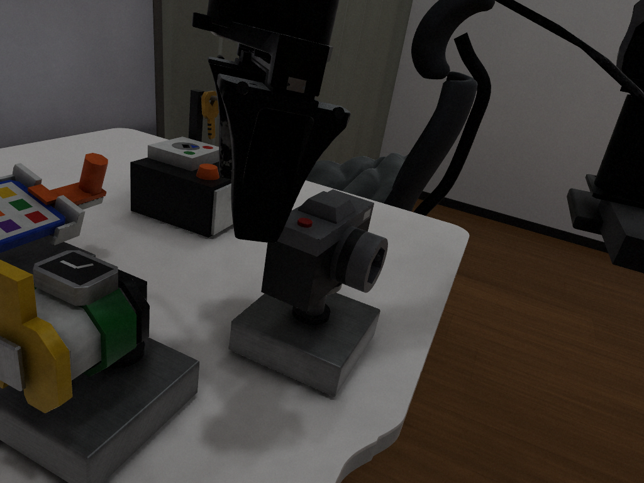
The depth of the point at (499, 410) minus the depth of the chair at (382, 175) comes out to -274 millimetres.
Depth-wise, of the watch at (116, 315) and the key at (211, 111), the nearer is the watch.
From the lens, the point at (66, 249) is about 379 millimetres away.
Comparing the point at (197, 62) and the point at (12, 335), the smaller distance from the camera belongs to the point at (12, 335).
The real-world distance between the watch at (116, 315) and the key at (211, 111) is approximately 374 millimetres.
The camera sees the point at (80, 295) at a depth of 221 millimetres.
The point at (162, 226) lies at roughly 504 millimetres from the camera.
